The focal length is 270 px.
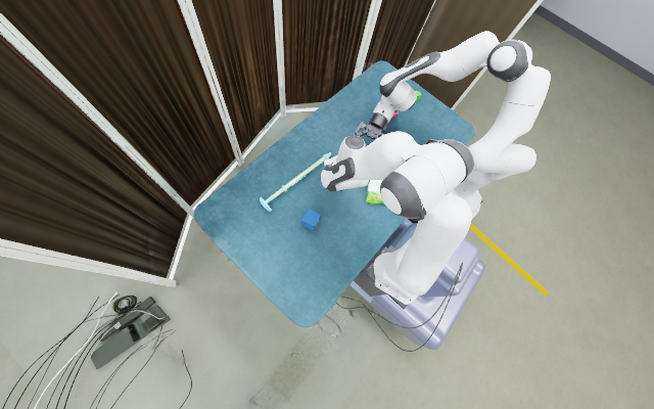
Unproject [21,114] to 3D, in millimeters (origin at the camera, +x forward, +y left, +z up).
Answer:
(691, 791, 235)

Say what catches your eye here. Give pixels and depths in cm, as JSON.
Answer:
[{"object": "dark grey panel", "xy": [113, 349], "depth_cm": 151.6}, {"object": "dark grey slab", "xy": [144, 306], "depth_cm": 160.1}]

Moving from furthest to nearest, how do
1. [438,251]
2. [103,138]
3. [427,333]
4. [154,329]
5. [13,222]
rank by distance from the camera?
[154,329], [427,333], [103,138], [13,222], [438,251]

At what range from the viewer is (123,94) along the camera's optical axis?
3.158 ft

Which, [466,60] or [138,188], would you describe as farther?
[138,188]

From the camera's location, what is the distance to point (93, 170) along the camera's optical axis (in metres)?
0.943

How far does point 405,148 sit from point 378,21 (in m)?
1.386

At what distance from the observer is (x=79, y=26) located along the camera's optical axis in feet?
2.452

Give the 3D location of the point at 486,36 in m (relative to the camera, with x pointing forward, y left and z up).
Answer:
(0.879, -0.527, 0.554)

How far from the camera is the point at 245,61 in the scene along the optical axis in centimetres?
144.7

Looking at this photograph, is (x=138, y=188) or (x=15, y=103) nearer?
(x=15, y=103)

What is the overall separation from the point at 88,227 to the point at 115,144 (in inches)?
12.77

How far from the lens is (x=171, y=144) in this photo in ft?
4.264

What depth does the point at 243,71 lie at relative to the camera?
147.2 centimetres

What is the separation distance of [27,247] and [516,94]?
1536mm

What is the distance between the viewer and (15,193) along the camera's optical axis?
0.706m

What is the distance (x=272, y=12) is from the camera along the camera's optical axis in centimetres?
142.7

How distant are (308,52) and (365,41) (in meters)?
0.368
